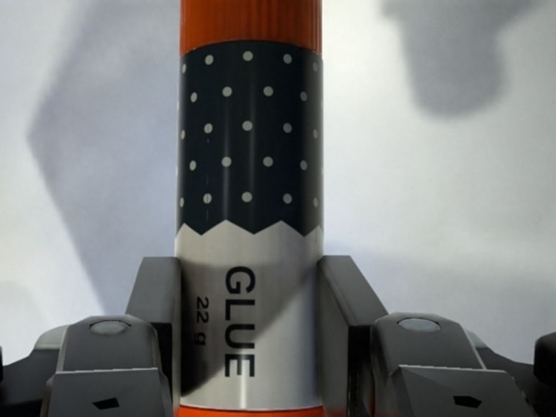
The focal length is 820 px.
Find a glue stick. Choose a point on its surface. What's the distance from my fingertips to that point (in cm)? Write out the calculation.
Where the fingertips would meet: pixel (249, 314), depth: about 14.8 cm
Glue stick: pixel (247, 232), depth: about 13.4 cm
Ahead = object depth - fingertip depth = 13.4 - 14.8 = -1.4 cm
Right of the fingertips: about -0.1 cm
Down from the fingertips: about -1.5 cm
Straight-line distance = sqrt(ahead^2 + right^2 + down^2) = sqrt((-1.4)^2 + (-0.1)^2 + (-1.5)^2) = 2.1 cm
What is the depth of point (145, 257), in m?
0.142
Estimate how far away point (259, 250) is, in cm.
13.4
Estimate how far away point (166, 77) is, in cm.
28.9
